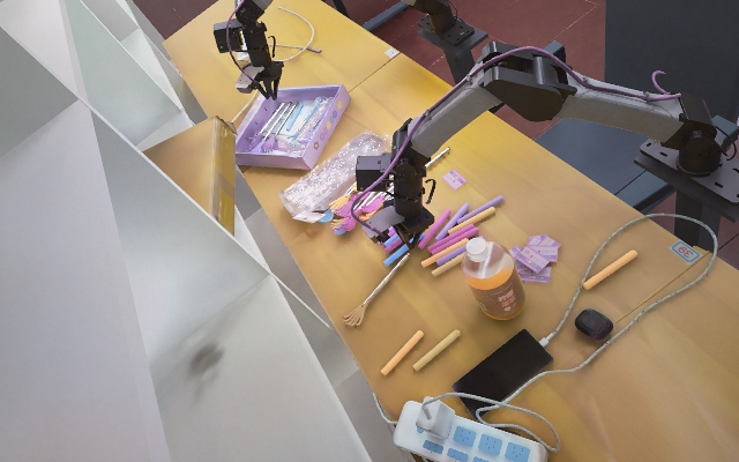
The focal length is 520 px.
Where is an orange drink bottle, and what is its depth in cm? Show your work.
Pixel: (502, 277)
Opposite edges: (472, 293), (517, 270)
Span in the image = sqrt((517 - 472)^2 + (293 - 270)^2) = 51 px
Real span: about 8.4 cm
Depth = focal length * real span / span in the image = 520 * 8.4 / 51 = 85.6 cm
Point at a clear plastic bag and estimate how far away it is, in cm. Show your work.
Pixel: (313, 189)
Opposite edges: (293, 203), (376, 139)
Span in the image = sqrt((376 - 293)^2 + (203 - 139)^2) = 105 px
Real span: about 27.0 cm
Depth = focal length * real span / span in the image = 520 * 27.0 / 105 = 133.7 cm
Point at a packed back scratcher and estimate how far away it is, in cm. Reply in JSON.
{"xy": [299, 131], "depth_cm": 148.1}
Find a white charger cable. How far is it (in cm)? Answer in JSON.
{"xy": [544, 340], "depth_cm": 89.2}
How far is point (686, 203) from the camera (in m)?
0.999
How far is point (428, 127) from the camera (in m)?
0.873
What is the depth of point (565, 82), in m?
0.801
